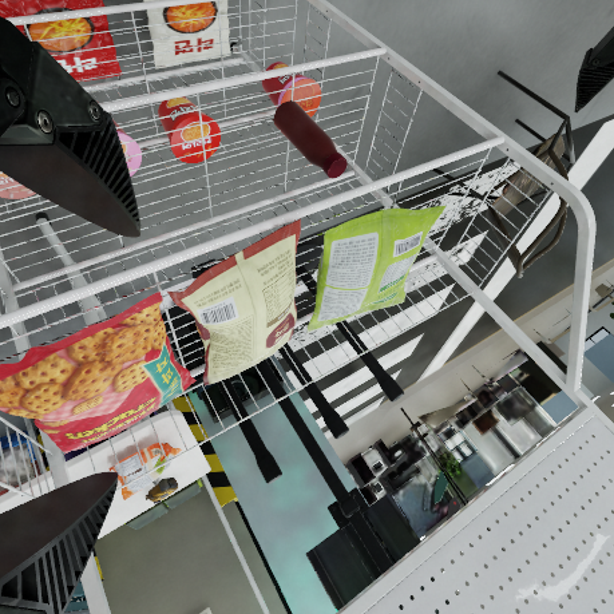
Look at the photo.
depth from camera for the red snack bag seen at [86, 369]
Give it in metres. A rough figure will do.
0.38 m

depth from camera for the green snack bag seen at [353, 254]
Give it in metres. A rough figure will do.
0.50 m

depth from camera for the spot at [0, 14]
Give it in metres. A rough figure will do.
0.76 m

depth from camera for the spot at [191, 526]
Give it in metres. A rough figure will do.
1.89 m

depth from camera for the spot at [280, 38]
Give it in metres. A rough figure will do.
1.19 m

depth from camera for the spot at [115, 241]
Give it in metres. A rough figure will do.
1.43 m

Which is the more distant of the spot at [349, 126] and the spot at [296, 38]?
The spot at [349, 126]

